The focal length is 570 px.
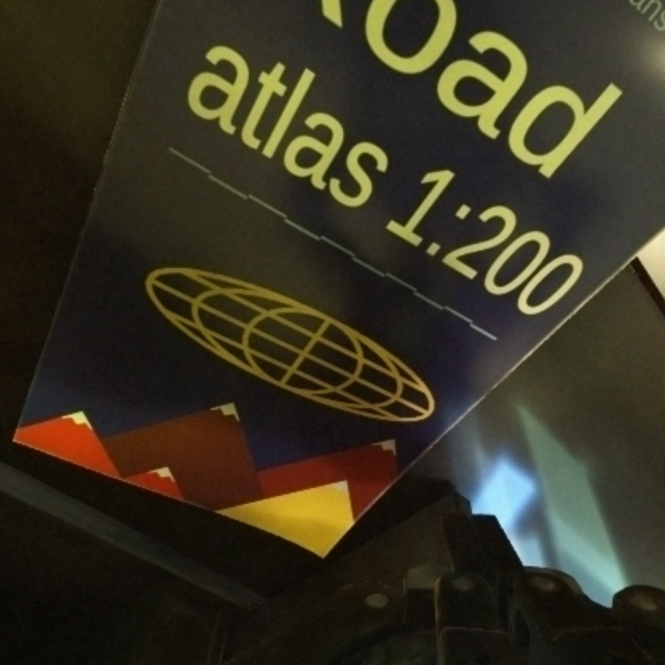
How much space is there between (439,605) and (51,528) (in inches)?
7.74

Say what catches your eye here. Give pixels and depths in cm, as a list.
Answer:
- thick navy book [455, 139]: 11.5 cm

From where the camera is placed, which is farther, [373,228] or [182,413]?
[182,413]

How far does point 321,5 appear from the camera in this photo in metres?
0.103

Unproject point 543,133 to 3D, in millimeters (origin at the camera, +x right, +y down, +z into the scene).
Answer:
(41, -39, 113)

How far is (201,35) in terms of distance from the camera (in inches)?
4.24

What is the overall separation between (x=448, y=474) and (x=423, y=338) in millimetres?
94

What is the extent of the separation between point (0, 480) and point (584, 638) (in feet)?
0.717

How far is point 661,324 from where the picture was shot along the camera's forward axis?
0.566ft

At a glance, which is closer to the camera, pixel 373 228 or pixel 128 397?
pixel 373 228

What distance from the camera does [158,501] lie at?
0.237m

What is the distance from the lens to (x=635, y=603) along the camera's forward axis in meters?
0.103

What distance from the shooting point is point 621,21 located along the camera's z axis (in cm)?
10.1

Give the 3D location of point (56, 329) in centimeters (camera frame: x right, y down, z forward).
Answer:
(-6.8, 0.0, 15.0)

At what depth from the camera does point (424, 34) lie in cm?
10.4

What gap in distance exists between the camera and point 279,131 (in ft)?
0.381

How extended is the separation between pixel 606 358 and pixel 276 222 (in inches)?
4.69

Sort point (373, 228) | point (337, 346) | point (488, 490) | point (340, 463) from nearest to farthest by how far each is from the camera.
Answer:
point (373, 228) < point (337, 346) < point (340, 463) < point (488, 490)
